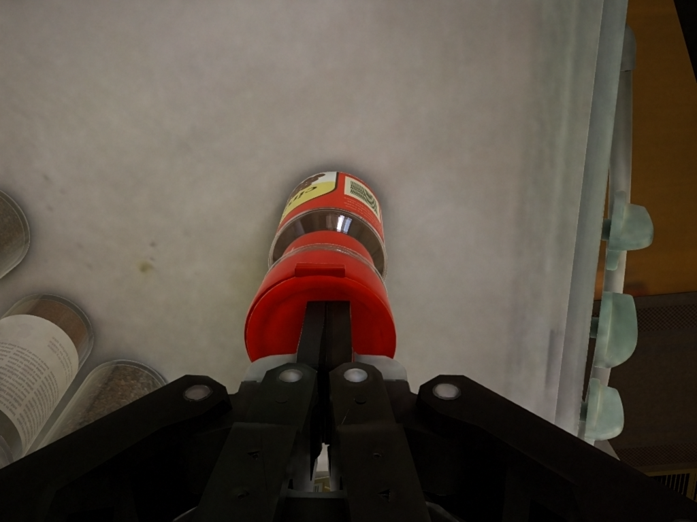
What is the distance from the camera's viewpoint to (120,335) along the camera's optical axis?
0.299 meters

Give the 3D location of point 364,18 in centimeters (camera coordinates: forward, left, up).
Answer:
(24.4, -0.6, 9.8)

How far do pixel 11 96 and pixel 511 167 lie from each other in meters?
0.217

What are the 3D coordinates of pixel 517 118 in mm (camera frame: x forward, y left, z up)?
(261, -73, 62)

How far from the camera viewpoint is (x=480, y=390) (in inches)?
4.80

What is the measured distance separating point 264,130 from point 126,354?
13.5 centimetres

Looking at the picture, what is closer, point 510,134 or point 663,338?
point 510,134

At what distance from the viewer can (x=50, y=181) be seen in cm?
26.8

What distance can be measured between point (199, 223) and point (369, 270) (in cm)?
12.1

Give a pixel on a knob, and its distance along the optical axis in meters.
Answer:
(597,412), 0.417 meters

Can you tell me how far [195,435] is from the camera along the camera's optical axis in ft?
0.383

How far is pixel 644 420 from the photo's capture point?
1490 mm

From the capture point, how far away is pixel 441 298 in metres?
0.294

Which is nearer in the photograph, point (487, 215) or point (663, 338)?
point (487, 215)

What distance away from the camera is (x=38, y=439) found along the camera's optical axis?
32.3 cm

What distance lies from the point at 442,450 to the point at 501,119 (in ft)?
0.591

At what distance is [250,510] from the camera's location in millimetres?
87

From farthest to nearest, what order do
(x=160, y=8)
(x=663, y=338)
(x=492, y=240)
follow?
(x=663, y=338) > (x=492, y=240) > (x=160, y=8)
